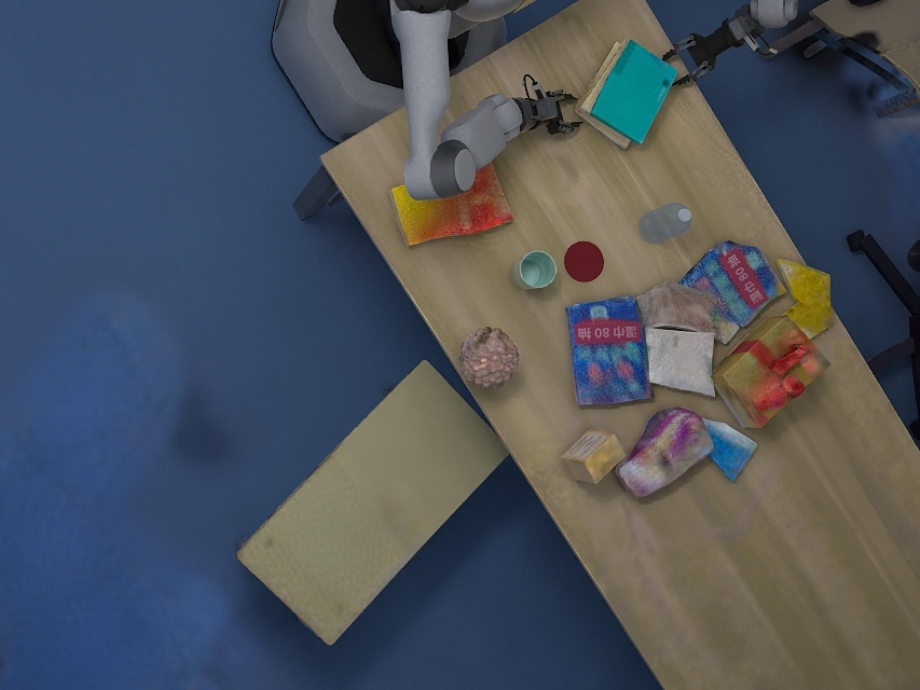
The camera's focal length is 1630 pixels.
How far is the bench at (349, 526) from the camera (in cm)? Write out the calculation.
Actual span ≈ 61.9 cm
Edges: (279, 598), (469, 404)
Span in pixels = √((469 − 279)² + (598 − 404)²) = 272 px
Depth = focal length × actual span ÷ span in pixels = 1630 × 61.9 ÷ 272 = 370.9 cm
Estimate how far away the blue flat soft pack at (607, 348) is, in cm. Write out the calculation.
Actual span ≈ 22.8 cm
Edges: (600, 300), (615, 402)
Span in pixels = √((615 − 600)² + (402 − 300)²) = 103 px
Depth = focal length × actual span ÷ span in pixels = 1630 × 22.8 ÷ 103 = 360.8 cm
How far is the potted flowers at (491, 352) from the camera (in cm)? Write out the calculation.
Actual span ≈ 12.4 cm
Edges: (471, 381), (505, 333)
Span in pixels = √((505 − 471)² + (381 − 333)²) = 59 px
Depth = focal length × actual span ÷ span in pixels = 1630 × 12.4 ÷ 59 = 342.6 cm
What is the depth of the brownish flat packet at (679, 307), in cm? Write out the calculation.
Actual span ≈ 22.8 cm
Edges: (635, 299), (731, 318)
Span in pixels = √((731 − 635)² + (318 − 299)²) = 98 px
Depth = focal length × actual span ÷ span in pixels = 1630 × 22.8 ÷ 98 = 379.2 cm
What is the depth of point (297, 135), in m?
4.20
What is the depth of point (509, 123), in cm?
336.2
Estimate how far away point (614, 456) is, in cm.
345.6
